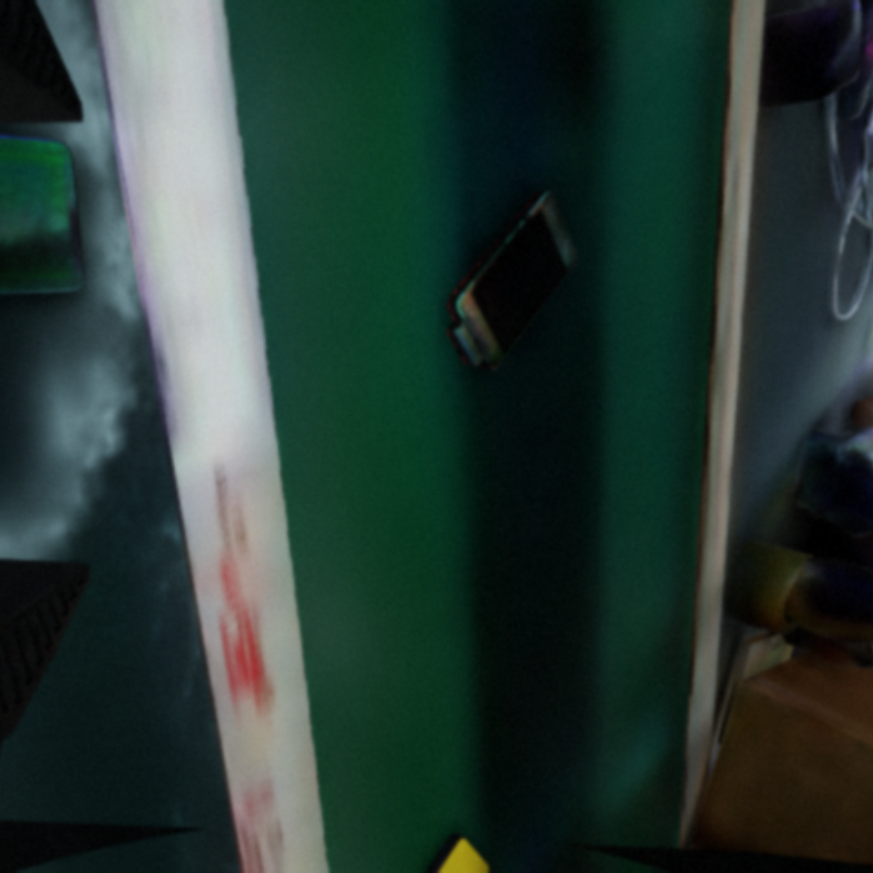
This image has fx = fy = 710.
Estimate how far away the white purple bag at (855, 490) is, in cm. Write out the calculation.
Actual span ~ 10.3 cm
Opposite edges: (848, 532), (868, 427)
Span in the image = sqrt((868 - 848)**2 + (532 - 427)**2) = 107 px
Depth = focal length * actual span / span in the image = 710 * 10.3 / 107 = 68.3 cm
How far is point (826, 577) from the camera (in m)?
0.609
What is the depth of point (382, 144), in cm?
32.4
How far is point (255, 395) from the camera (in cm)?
30.1
